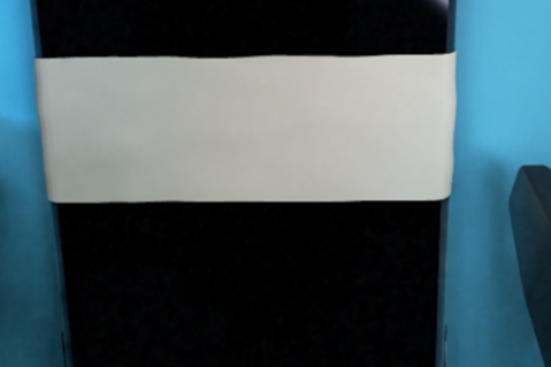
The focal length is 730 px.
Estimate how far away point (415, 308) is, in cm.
12.7
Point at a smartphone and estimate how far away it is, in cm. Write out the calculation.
Pixel: (288, 218)
Edge pixels: (33, 39), (455, 39)
Size in pixels = 455 - 33 = 422 px
Actual size: about 6.7 cm
Distance from the camera = focal length * actual size / size in pixels = 730 * 6.7 / 422 = 11.6 cm
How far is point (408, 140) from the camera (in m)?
0.120
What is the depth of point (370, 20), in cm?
11.5
